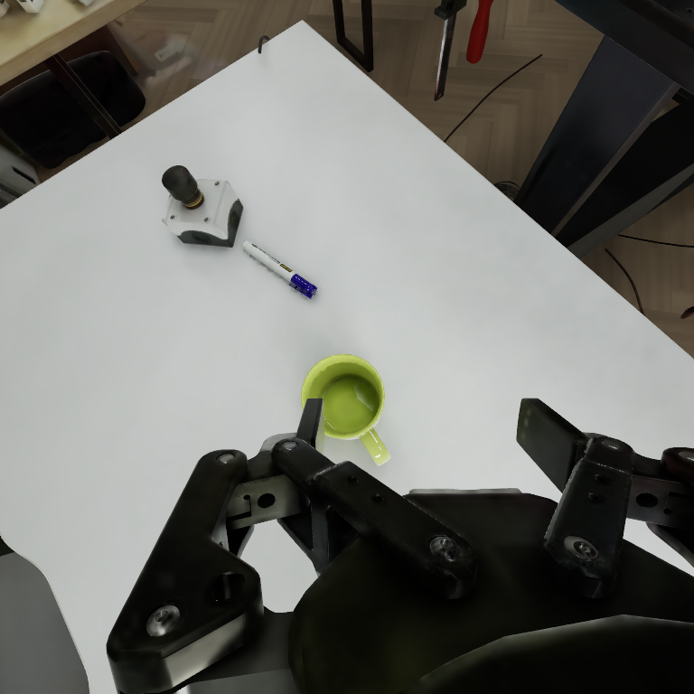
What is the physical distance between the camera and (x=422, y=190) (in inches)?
20.64

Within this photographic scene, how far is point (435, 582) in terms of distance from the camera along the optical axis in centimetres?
6.2

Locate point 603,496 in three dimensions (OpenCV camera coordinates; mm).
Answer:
(58, 34, 80)

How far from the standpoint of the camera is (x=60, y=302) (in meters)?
0.517

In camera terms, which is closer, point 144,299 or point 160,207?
point 144,299

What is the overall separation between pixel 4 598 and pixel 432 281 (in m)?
0.977

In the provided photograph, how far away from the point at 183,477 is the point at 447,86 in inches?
70.07

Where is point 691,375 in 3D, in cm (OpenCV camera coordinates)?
(41.5, 3.4, 42.4)

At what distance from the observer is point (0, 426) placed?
471 millimetres

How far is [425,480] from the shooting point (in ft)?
1.358

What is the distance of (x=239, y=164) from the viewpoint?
0.563 m

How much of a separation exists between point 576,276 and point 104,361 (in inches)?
25.67

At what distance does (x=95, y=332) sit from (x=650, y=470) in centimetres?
60.0

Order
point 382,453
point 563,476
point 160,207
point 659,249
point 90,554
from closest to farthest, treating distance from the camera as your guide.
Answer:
point 563,476
point 382,453
point 90,554
point 160,207
point 659,249

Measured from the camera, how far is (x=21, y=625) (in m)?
0.671

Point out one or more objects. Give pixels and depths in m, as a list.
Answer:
- emergency stop button box [219, 215]: 0.473 m
- white marker [248, 245]: 0.503 m
- yellow green cup [343, 397]: 0.441 m

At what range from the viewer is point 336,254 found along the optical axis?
1.658 ft

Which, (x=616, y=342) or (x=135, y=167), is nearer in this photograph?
(x=616, y=342)
